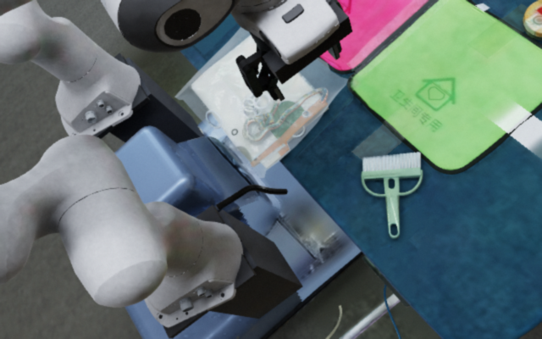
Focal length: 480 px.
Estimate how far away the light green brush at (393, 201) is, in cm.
88.5
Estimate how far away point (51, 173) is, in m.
0.580
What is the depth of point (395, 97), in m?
0.920
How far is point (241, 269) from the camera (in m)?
0.893
